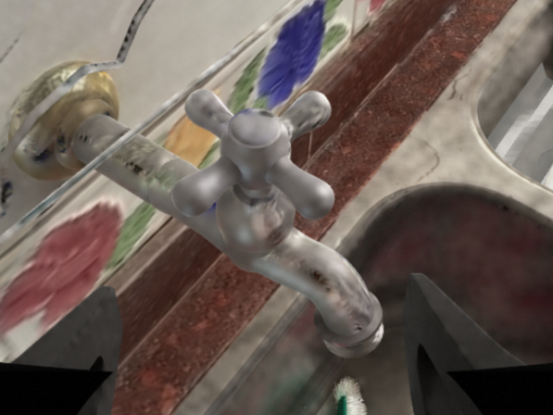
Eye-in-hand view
Query: does the point at (219, 409) sit closer to the lens than the green long dish brush at (350, 397) does
Reply YES or NO.
Result: YES.
Query: depth from camera for the point at (478, 172)
I need it in inches.
Result: 20.5
Query: Could you estimate how far the point at (391, 205) is from the camera? I need it in inches.
Result: 19.9
Query: Not the pixel distance, the real one: how far is the point at (478, 172) from the green long dish brush at (350, 397)? I need it in inches.
Result: 10.1
